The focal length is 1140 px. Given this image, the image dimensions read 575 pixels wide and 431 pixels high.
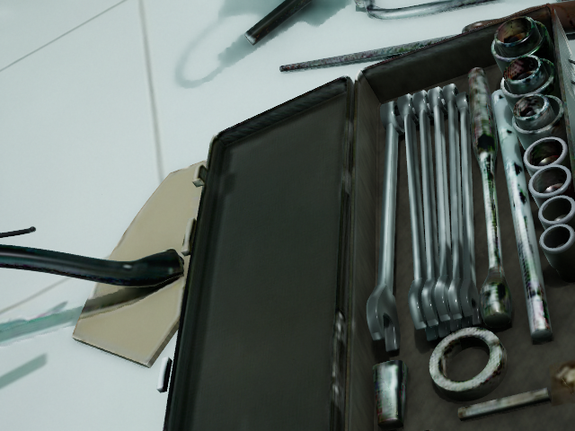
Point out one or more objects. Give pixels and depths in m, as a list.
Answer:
- long silver bar (525,224): 0.801 m
- combination wrench (469,303): 0.763 m

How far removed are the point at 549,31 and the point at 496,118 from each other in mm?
91

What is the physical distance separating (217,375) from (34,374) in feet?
0.73

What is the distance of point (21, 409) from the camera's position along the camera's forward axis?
0.96 metres

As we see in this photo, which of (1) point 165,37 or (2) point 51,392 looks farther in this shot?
(1) point 165,37

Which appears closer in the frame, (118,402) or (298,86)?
(118,402)

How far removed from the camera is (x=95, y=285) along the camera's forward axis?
1.01 meters

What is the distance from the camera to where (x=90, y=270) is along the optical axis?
945mm

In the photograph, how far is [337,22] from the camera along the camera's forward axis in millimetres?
1112

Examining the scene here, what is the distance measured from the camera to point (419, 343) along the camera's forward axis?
2.608 ft

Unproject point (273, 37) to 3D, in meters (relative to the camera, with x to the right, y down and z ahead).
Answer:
(-0.014, -0.180, 1.151)

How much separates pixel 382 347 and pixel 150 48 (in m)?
0.57

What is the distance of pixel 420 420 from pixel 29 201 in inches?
22.37

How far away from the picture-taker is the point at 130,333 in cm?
94.9

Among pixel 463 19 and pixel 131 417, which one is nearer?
pixel 131 417

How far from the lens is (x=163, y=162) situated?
1.10 meters

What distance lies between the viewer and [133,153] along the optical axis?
113.5 centimetres

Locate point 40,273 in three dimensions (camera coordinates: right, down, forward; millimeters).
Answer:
(-233, 55, 1078)
